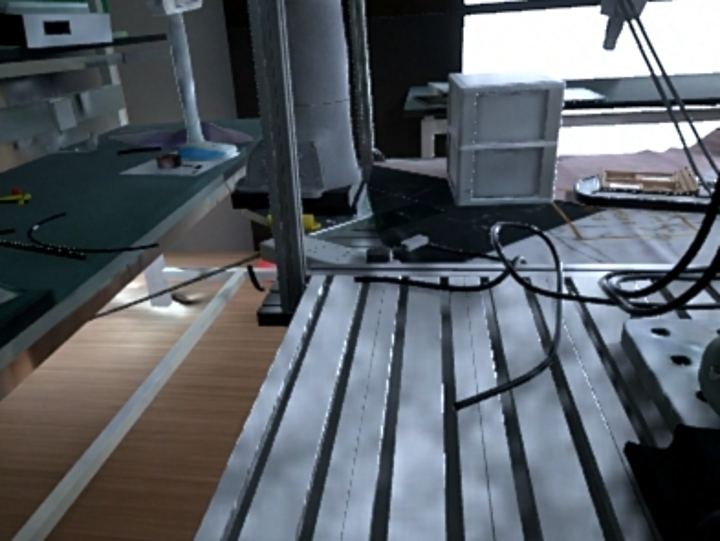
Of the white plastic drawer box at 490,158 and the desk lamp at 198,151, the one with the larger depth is the desk lamp.
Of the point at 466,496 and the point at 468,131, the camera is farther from the point at 468,131.
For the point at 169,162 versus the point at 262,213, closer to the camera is the point at 262,213.
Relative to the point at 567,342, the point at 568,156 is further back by 85.7 centimetres.
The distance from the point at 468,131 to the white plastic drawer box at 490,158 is 6.6 centimetres.
